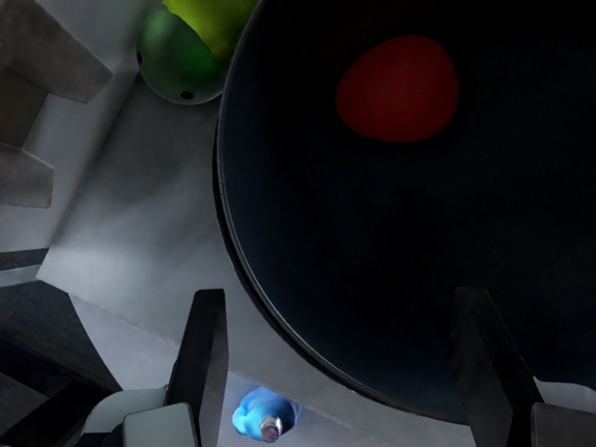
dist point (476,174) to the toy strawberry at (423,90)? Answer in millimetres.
48 mm
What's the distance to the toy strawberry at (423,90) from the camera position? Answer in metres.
0.207 m
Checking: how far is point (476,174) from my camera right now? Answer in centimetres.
23.6 cm
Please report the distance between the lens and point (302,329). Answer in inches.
7.7 in
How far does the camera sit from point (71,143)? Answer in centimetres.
21.5 cm
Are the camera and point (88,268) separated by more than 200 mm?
Yep
